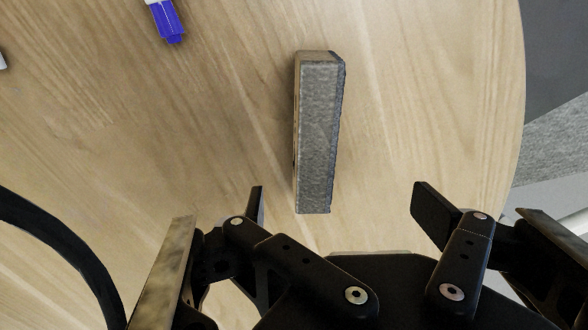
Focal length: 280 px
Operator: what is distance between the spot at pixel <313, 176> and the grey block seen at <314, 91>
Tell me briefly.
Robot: It's about 6.7 centimeters.
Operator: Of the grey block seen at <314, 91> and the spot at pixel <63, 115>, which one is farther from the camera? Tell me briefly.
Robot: The spot at pixel <63, 115> is more distant.
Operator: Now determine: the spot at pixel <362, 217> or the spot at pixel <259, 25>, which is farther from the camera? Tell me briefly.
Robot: The farther one is the spot at pixel <362, 217>.
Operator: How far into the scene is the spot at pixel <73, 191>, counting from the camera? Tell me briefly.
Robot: About 27.1 centimeters from the camera.
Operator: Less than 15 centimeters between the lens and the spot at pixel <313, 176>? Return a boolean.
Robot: False
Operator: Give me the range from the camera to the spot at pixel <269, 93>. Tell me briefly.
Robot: That's 23.2 centimeters.
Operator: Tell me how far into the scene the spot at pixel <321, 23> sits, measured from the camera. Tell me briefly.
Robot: About 20.7 centimeters from the camera.
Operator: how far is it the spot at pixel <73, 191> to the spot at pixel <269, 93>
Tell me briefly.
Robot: Close to 21.5 centimeters.
